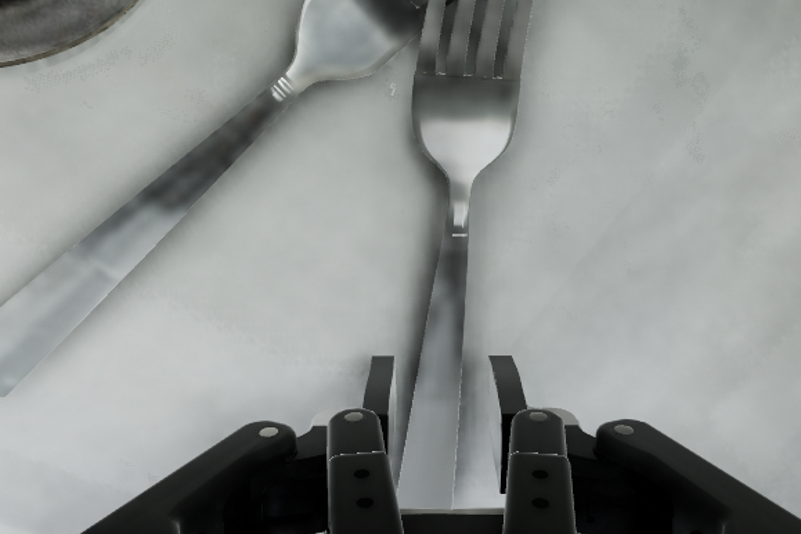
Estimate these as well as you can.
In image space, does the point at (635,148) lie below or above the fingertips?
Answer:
Above.
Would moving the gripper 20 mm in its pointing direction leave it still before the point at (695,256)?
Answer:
No.
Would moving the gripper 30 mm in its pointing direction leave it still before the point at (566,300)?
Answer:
No.
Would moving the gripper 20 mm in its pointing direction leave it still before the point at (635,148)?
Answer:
No.
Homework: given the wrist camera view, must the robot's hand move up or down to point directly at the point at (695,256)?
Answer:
Up.
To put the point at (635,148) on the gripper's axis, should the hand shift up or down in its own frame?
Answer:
Up.
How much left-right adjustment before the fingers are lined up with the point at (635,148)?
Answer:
Right by 55 mm.
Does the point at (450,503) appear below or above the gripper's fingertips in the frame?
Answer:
Below.
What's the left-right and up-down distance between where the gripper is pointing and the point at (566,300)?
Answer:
Right by 38 mm and up by 23 mm.
